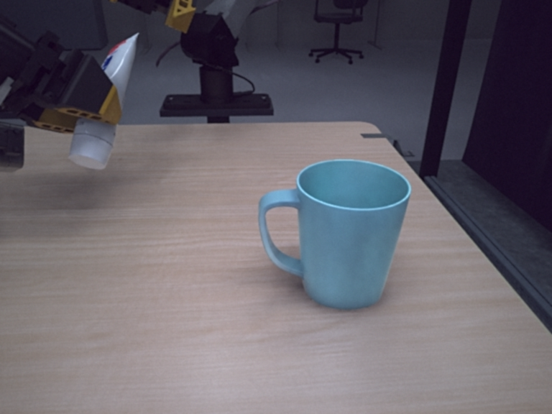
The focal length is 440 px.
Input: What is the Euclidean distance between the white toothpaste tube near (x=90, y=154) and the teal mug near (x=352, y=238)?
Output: approx. 28.6 cm
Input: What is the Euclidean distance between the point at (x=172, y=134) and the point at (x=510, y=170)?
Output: approx. 165.8 cm
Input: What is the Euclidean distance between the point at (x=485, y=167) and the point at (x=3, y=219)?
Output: approx. 205.5 cm
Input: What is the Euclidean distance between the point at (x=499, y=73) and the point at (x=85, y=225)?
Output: approx. 194.5 cm
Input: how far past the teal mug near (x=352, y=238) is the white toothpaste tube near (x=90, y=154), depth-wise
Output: approx. 12.9 cm
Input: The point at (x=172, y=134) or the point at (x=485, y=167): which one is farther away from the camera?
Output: the point at (x=485, y=167)
